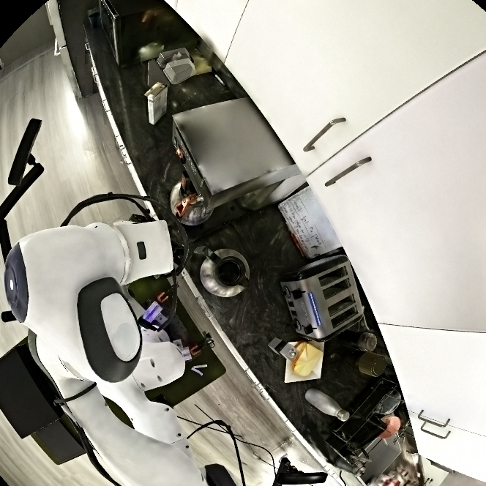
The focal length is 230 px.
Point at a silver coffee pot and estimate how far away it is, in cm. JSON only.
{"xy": [217, 273], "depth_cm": 69.3}
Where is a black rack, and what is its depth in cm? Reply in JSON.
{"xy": [340, 446], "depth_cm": 79.8}
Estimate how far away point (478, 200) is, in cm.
20.5
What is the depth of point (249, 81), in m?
0.437
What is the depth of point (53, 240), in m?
0.147
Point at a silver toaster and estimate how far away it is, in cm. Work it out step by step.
Position in the image: (331, 298)
Endpoints: (310, 263), (334, 336)
Size in the image = √((334 − 310)² + (336 − 263)²) = 77 px
Real size ≈ 28.4 cm
Distance = focal length × real size ÷ size in the image = 230 × 28.4 ÷ 77 = 84.8 cm
